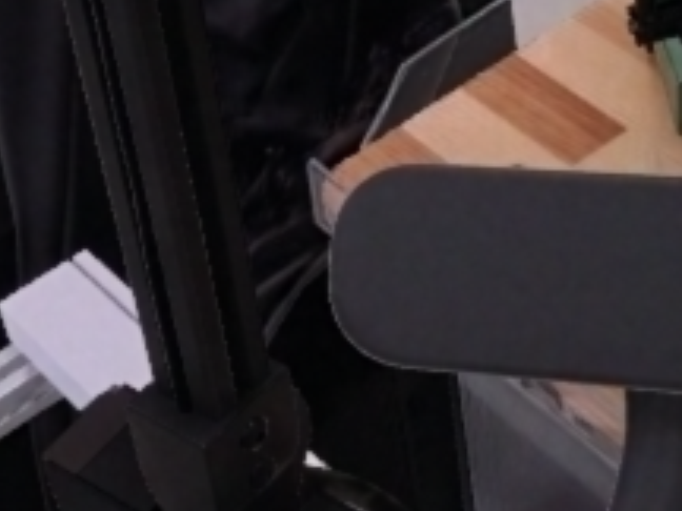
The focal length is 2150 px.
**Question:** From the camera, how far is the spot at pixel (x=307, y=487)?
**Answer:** Approximately 58.8 centimetres

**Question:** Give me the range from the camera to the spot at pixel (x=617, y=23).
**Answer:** Approximately 87.5 centimetres

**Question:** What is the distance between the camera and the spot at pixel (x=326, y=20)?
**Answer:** Approximately 96.4 centimetres

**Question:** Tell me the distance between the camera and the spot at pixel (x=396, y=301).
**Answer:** Approximately 29.2 centimetres

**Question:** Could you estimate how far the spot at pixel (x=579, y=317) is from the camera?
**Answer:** Approximately 28.4 centimetres

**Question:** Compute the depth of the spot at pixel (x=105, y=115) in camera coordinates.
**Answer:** Approximately 43.8 centimetres

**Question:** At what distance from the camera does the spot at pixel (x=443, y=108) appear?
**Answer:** Approximately 85.3 centimetres

